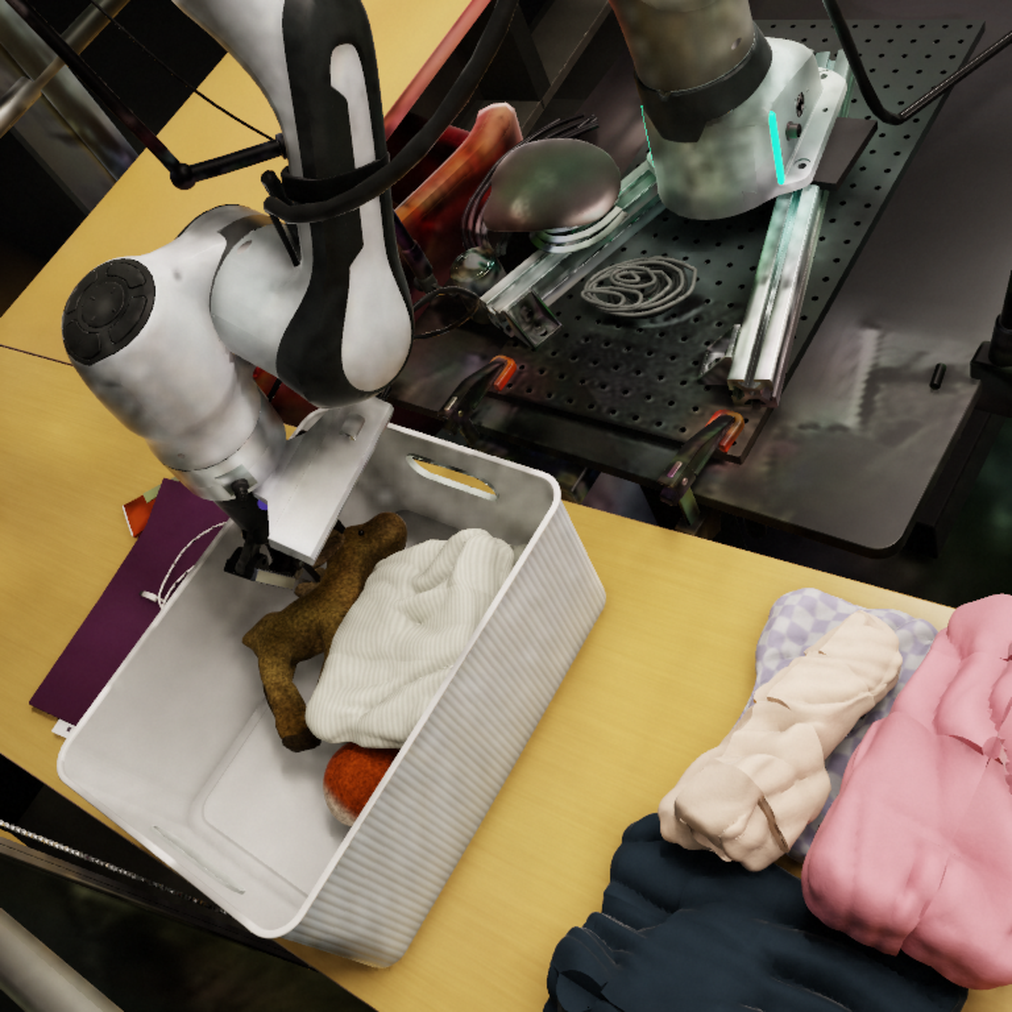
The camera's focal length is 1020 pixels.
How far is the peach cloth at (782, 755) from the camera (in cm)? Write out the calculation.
Real size ≈ 20.4 cm
Endpoints: (705, 849), (889, 627)
Size in the image = √((889 − 705)² + (849 − 627)²) = 288 px
Depth = focal length × real size ÷ size in the image = 1020 × 20.4 ÷ 288 = 72.2 cm
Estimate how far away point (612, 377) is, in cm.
100.4
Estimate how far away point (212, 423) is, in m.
0.684
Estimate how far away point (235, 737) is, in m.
0.960
